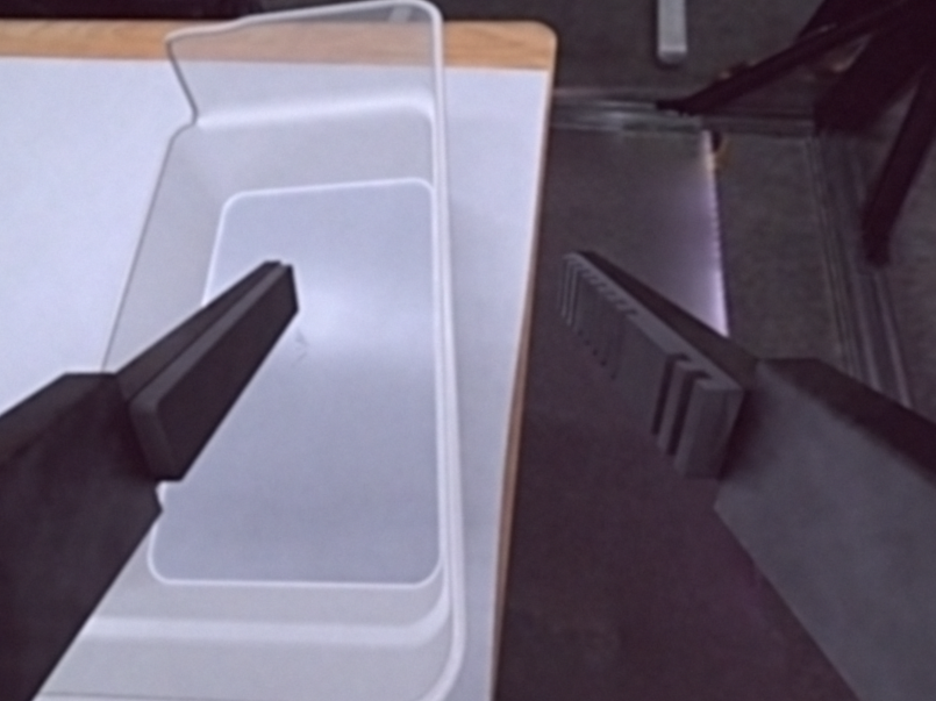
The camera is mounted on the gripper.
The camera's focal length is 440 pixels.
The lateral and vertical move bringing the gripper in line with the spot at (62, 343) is 7.9 inches to the left and 3.0 inches down.
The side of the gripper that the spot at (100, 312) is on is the left.
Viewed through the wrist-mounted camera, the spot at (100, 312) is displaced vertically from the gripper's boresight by 2.5 inches down.
